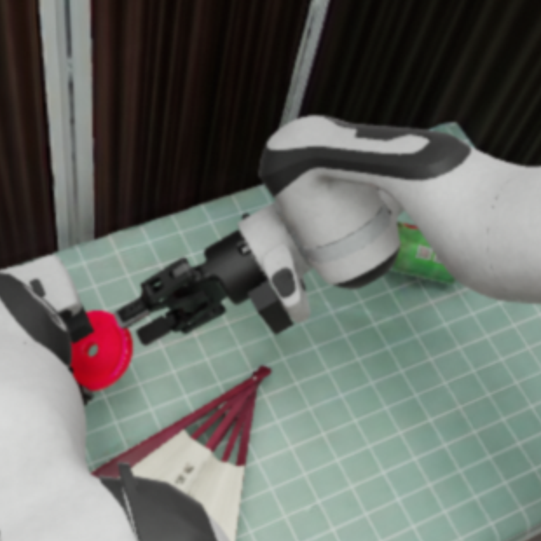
**Question:** distance camera the folding hand fan at (180, 449)
I need it in inches. Number only.
**Answer:** 44.7

**Question:** depth from camera for point (410, 459)
I need it in inches. Number only.
**Answer:** 47.1

**Question:** What's the range from the camera to point (369, 384) in inches? Number only.
**Answer:** 48.9

**Question:** farther from camera: point (290, 369) than point (342, 138)? True or false?
**Answer:** True.

**Question:** Which is more close to camera, point (384, 522) or point (410, 135)?
**Answer:** point (410, 135)

**Question:** From the camera's point of view, is point (109, 342) more than 110 in away? True or false?
**Answer:** False.

**Question:** I need the actual distance from point (384, 522) to the folding hand fan at (180, 449), not the on-screen one. I need it in inches. Number only.
**Answer:** 10.6

